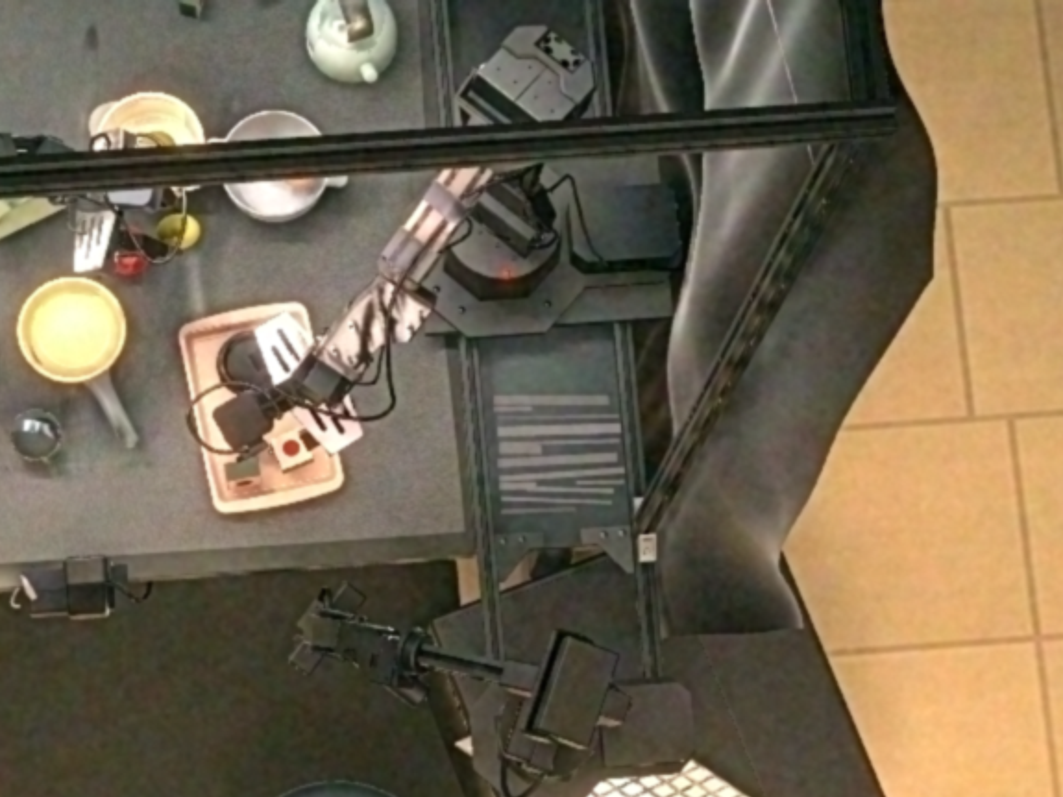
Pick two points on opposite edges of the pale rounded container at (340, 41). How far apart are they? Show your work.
Real size: about 9.9 cm
Opposite edges: (306, 41), (397, 41)
Size in pixels = 397 - 306 = 91 px
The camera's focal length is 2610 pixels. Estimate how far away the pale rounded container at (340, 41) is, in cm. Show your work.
Depth = focal length * real size / size in pixels = 2610 * 9.9 / 91 = 283.9 cm
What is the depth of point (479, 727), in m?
2.732
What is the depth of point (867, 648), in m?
3.555
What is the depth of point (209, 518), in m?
2.796
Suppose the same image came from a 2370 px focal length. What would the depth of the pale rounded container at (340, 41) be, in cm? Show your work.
Depth = focal length * real size / size in pixels = 2370 * 9.9 / 91 = 257.8 cm
